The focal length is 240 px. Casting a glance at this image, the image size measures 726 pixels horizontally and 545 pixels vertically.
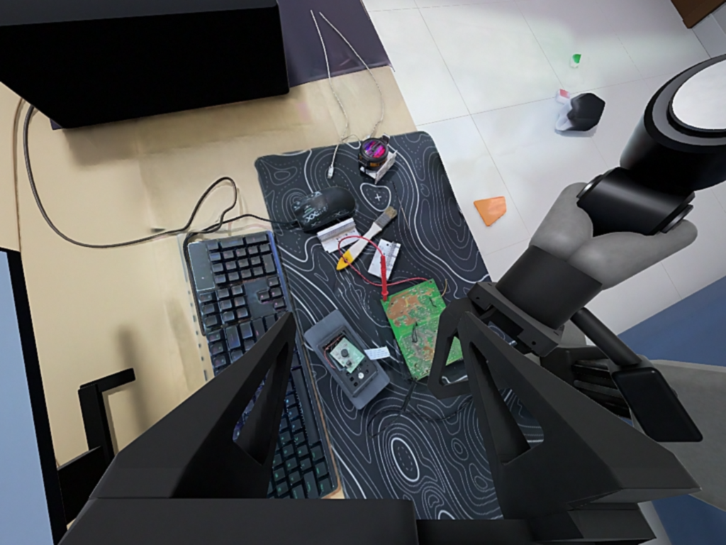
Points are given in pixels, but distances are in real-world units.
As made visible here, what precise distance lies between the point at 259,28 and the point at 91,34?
223 millimetres

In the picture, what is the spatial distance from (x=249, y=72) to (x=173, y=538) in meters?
0.61

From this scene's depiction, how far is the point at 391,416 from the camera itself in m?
0.42

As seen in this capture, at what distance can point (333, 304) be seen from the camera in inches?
17.42

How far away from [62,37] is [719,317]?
1.82 m

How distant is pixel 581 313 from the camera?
0.18 metres

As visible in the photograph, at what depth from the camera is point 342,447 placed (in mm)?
398

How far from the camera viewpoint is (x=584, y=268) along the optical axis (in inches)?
6.62

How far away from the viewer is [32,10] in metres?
0.30

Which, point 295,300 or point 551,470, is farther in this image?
point 295,300

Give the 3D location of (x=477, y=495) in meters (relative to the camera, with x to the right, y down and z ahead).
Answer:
(0.203, 0.395, 0.421)

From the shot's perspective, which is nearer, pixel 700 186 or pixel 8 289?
pixel 700 186

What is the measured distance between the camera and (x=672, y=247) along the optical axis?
0.532 feet

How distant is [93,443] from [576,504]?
540 millimetres

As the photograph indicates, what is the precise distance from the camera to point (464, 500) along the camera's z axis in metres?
0.41

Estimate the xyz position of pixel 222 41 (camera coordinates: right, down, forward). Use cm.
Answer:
(-22.7, -37.4, 38.5)

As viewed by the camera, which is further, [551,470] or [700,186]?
[700,186]
